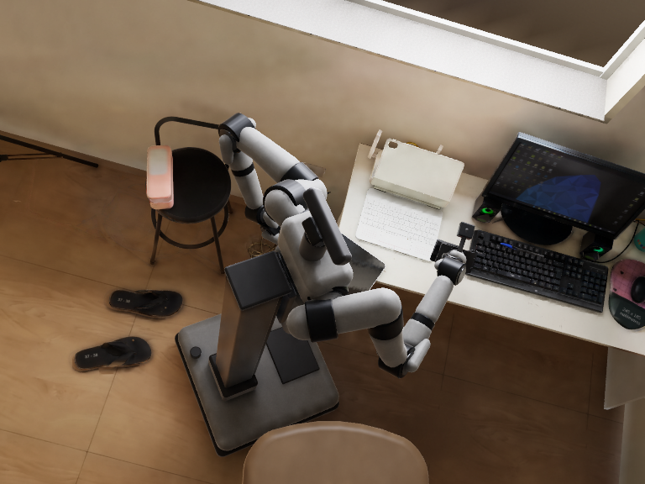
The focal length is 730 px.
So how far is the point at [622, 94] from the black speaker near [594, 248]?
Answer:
0.53 meters
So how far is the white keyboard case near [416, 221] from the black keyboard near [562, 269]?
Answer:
0.48 meters
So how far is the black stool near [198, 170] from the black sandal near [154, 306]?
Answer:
0.62 meters
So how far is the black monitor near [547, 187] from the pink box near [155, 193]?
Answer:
1.25 meters
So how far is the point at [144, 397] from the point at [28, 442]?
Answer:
0.42 meters
